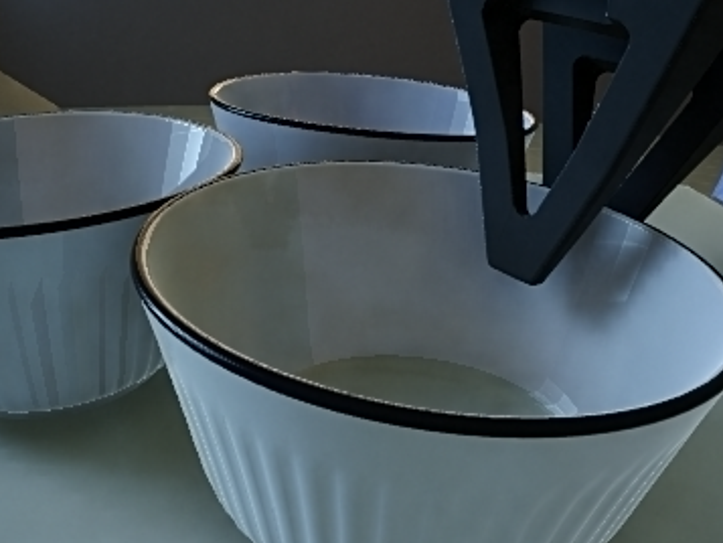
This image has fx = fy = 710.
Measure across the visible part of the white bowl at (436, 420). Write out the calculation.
Actual span ≈ 7.7 cm
Edges: (146, 313), (674, 454)
Span in pixels = √((674 - 146)² + (454 - 313)²) = 547 px
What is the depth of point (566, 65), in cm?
18.6
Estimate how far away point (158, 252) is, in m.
0.121
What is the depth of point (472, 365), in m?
0.185
